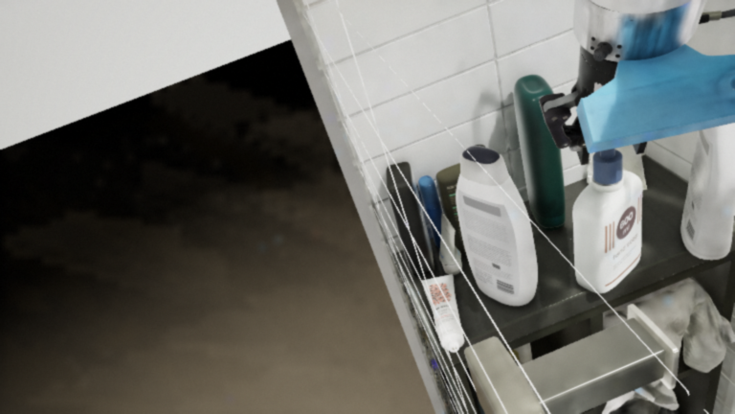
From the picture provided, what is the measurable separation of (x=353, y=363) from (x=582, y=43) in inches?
65.83

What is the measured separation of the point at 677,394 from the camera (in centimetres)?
97.6

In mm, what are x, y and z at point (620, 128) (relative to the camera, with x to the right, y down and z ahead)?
(179, -55, 351)

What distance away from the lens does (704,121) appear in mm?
339

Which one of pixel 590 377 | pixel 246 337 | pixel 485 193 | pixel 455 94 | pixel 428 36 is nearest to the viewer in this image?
pixel 590 377

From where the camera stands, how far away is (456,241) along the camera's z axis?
739 mm

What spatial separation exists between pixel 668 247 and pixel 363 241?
183.4 centimetres

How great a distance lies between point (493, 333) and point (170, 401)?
176.9 centimetres

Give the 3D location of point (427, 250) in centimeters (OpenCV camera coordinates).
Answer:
(8.6, 6.3, 71.5)

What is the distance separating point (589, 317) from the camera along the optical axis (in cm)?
67.5

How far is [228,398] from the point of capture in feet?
6.313

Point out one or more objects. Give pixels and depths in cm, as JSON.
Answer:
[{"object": "white lotion bottle", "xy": [507, 275], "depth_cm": 62.4}]

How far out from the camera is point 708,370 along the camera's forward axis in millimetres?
790

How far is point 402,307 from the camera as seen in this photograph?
89.6 cm

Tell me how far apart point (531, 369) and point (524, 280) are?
385 mm

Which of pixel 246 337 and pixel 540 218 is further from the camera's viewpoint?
pixel 246 337

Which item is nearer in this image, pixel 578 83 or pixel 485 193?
pixel 578 83

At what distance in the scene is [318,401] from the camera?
1796 millimetres
